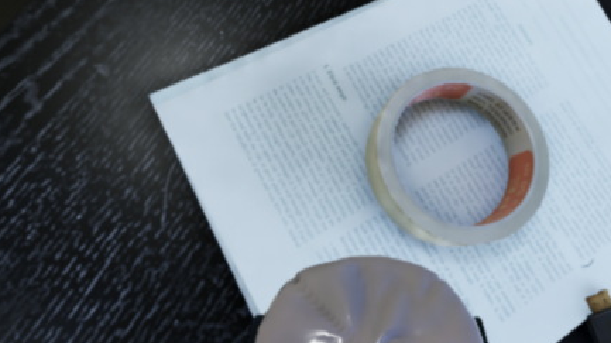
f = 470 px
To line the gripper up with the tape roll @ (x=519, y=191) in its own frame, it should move 8.6 centimeters to the right and 4.2 centimeters down.
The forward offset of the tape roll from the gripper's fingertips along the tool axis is 12.3 centimeters.
